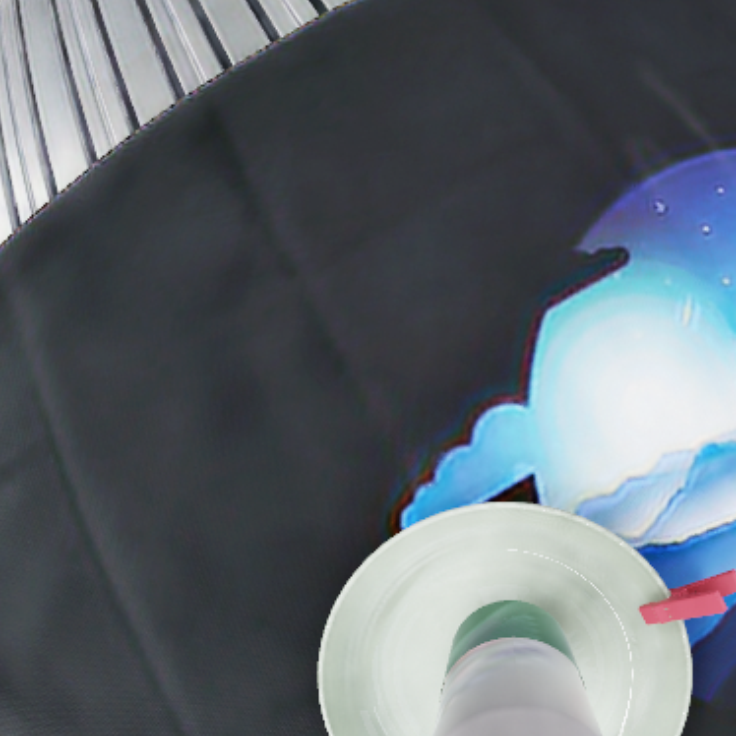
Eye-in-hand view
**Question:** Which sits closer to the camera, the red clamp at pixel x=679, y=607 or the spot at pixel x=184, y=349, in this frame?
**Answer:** The red clamp at pixel x=679, y=607

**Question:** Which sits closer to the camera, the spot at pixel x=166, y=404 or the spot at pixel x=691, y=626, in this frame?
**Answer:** The spot at pixel x=691, y=626

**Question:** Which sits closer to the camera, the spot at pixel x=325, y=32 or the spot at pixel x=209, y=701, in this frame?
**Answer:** The spot at pixel x=209, y=701

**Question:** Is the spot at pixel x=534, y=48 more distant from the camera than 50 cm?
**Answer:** No

